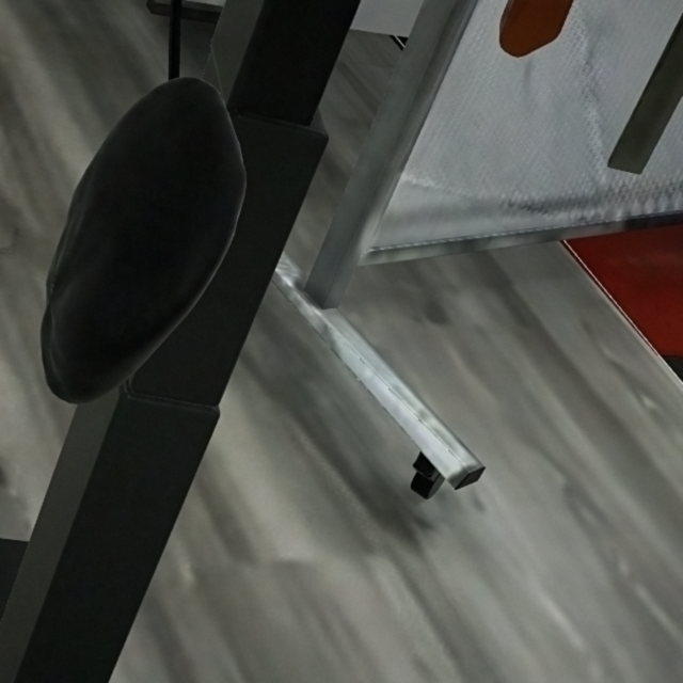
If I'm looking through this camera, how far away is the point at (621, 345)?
7.3 ft
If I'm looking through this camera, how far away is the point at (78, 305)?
1.7 ft
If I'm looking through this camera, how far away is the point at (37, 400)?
5.5 ft
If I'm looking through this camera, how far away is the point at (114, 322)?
1.6 ft
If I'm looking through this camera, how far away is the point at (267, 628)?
5.0 ft
